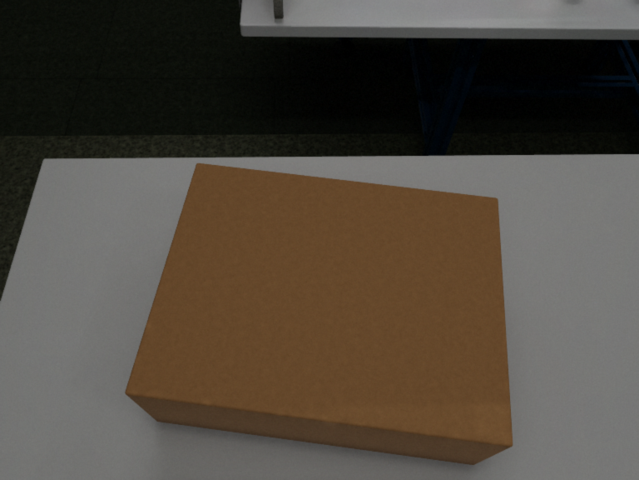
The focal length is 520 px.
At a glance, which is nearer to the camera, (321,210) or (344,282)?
(344,282)

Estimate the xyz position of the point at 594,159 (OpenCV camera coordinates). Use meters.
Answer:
(0.307, -0.090, 0.581)

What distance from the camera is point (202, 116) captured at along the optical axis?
5.172 ft

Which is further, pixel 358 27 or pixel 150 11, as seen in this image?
pixel 150 11

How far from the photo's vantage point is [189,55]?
1.71 meters

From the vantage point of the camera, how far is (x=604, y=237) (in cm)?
53.0

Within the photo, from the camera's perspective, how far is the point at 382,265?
40.4cm

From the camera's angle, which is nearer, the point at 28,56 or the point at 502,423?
the point at 502,423

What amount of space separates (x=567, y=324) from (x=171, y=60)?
1556 millimetres

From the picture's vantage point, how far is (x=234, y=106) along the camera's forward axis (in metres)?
1.60

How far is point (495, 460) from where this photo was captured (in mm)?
419

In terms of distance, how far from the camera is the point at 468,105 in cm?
163.0

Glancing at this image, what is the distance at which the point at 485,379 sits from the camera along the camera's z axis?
0.36 metres

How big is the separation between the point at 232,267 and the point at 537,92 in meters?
1.35

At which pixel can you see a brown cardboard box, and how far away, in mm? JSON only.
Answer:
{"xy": [299, 352], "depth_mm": 367}

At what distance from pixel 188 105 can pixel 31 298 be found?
122.0cm

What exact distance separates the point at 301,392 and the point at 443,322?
115 mm

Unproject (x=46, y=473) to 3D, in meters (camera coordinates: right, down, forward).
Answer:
(-0.212, 0.181, 0.405)
